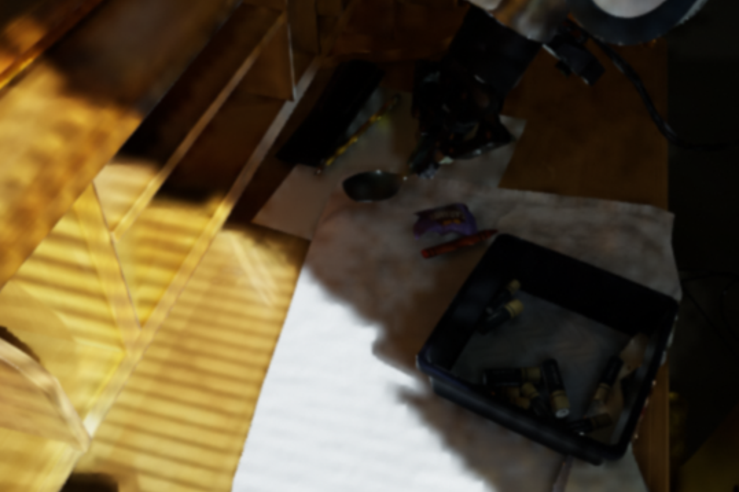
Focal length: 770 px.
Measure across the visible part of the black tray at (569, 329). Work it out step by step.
Physical size ≈ 17.2 cm
Opposite edges: (447, 307), (650, 389)
Size in the image = √((650 - 447)² + (389 - 307)²) = 219 px
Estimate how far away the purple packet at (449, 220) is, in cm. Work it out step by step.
Physical size ≈ 6.2 cm
Opposite edges: (416, 222), (475, 219)
Size in the image = √((475 - 416)² + (222 - 219)²) = 59 px
Distance from the camera = focal length × physical size / size in the image = 770 × 6.2 / 59 = 80.9 cm
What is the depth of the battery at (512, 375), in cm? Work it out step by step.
Physical size ≈ 4.8 cm
Opposite edges: (483, 375), (541, 375)
Size in the image = 541 - 483 = 58 px
Distance from the camera = focal length × physical size / size in the image = 770 × 4.8 / 58 = 63.7 cm
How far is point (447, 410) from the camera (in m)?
0.63
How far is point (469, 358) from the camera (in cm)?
66.9
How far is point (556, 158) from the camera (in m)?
0.89
